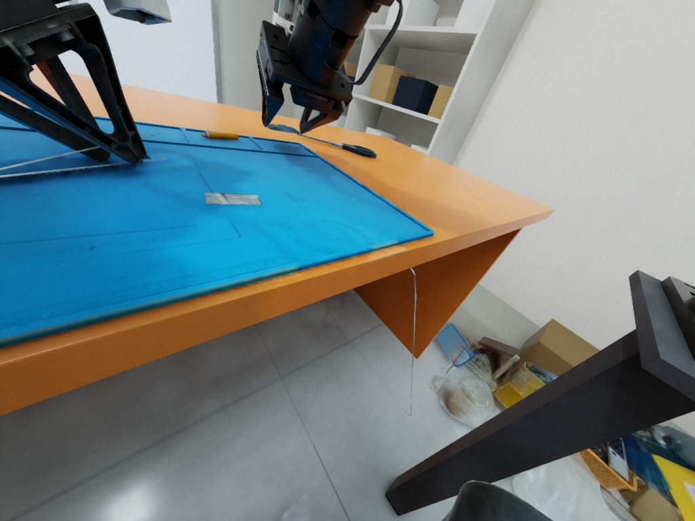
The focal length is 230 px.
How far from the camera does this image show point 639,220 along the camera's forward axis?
3.215 ft

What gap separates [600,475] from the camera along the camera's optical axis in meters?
0.717

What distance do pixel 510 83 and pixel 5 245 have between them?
1783 mm

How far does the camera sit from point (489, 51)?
1101 mm

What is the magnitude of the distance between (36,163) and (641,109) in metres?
1.688

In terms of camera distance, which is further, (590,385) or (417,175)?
(417,175)

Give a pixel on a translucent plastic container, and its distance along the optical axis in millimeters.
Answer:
(472, 401), 748 millimeters

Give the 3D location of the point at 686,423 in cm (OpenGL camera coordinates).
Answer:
(147.4, -70.9, -99.0)

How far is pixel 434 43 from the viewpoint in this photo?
4.372 feet

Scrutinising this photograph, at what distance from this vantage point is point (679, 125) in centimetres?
86.6

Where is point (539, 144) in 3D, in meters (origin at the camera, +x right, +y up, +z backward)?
(0.993, 0.601, -1.175)

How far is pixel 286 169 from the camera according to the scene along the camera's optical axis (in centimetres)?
27.3

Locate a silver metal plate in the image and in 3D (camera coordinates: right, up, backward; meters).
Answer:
(214, 197), at (-0.102, 0.048, -0.174)

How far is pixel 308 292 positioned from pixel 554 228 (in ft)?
5.061

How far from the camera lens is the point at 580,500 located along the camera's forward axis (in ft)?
1.740

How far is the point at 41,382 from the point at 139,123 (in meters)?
0.307

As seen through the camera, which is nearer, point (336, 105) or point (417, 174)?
point (336, 105)

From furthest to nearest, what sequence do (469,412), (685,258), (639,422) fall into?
(685,258)
(469,412)
(639,422)

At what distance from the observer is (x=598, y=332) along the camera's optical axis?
3.758 feet
